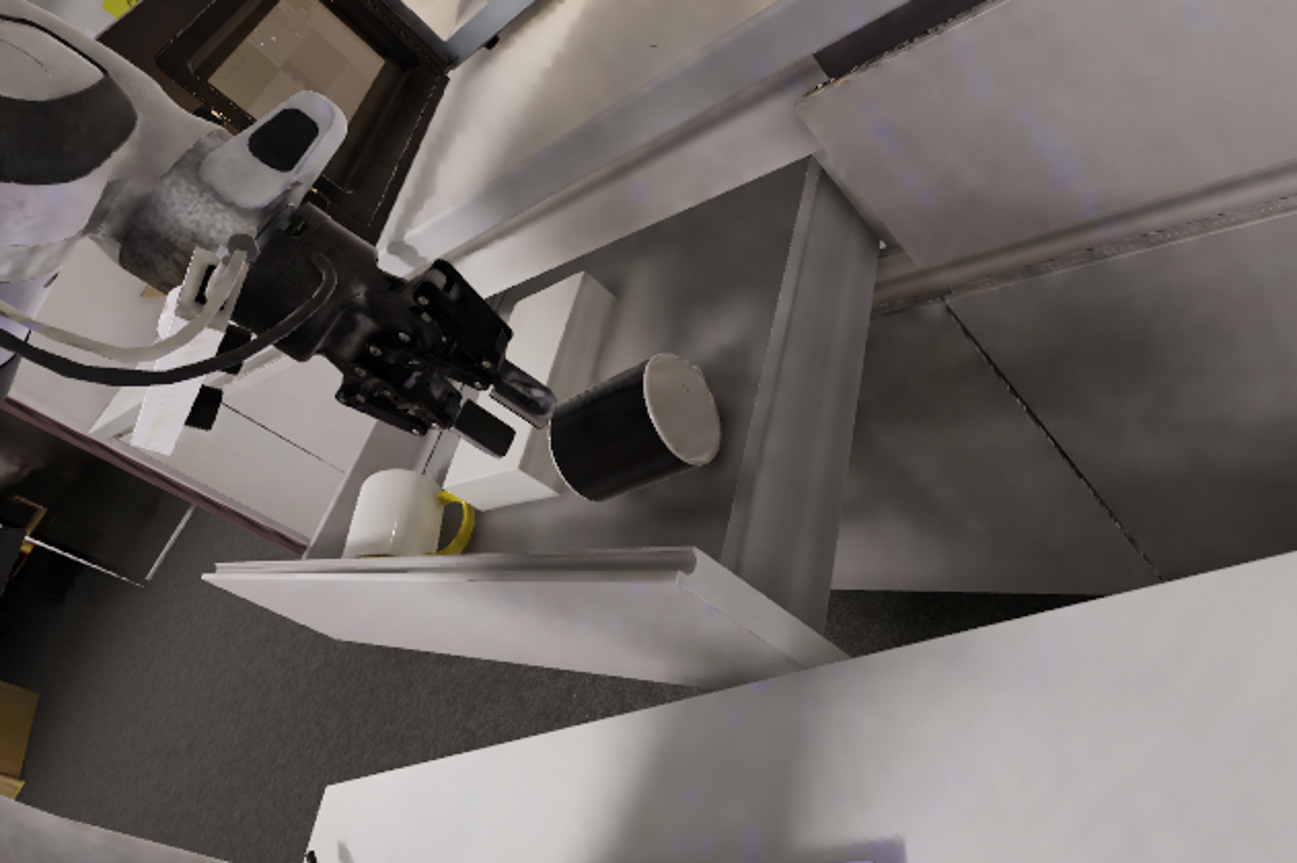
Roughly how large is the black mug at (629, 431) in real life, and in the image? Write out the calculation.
Actual size ~ 12.1 cm
Opposite edges: (555, 463), (711, 396)
Size in the image = sqrt((711 - 555)**2 + (463 - 396)**2) = 170 px
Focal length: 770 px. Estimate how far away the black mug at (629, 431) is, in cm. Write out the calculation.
Distance = focal length * actual size / size in the image = 770 * 12.1 / 170 = 54.8 cm
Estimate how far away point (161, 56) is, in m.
0.574
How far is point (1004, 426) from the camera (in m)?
0.637
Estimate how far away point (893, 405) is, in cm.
66.1
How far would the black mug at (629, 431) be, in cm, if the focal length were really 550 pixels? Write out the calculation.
Distance = focal length * actual size / size in the image = 550 * 12.1 / 170 = 39.1 cm
